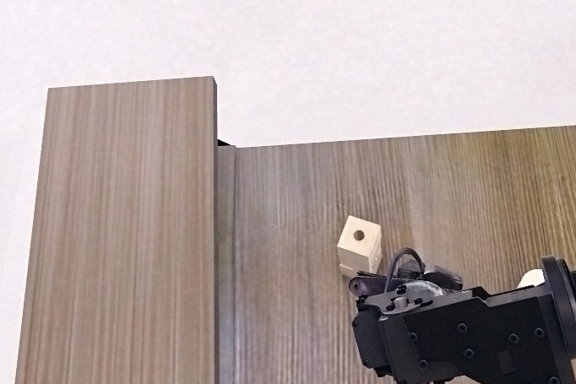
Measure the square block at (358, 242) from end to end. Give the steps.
Actual size: about 3.8 cm
Endpoints: (352, 260), (366, 221)
Size in the image = sqrt((366 - 352)^2 + (260 - 221)^2) = 41 px
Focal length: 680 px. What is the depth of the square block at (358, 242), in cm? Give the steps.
Depth = focal length * actual size / size in the image = 680 * 3.8 / 41 = 63.0 cm
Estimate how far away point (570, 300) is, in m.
0.30
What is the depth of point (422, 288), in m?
0.40
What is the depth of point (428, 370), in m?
0.33
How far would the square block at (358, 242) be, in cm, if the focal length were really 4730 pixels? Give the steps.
Depth = focal length * actual size / size in the image = 4730 * 3.8 / 41 = 438.4 cm
